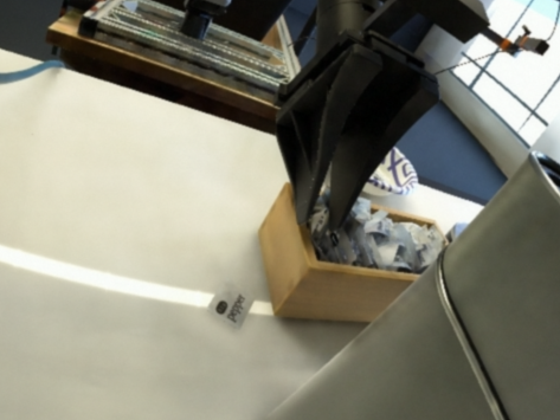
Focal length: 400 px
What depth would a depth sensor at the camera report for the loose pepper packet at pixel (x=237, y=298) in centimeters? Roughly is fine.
29 centimetres.
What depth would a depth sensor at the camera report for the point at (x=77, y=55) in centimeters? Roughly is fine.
67 centimetres.
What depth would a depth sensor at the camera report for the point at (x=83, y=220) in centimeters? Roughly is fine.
27 centimetres.
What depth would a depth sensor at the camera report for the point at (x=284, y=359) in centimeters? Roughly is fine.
27 centimetres.
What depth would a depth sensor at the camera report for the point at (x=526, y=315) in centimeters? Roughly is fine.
8 centimetres.
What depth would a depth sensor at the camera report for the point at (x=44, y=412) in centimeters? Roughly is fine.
17 centimetres.
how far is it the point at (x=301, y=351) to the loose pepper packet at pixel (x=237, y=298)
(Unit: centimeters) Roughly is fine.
6 centimetres.
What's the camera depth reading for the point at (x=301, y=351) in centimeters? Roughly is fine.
28 centimetres.
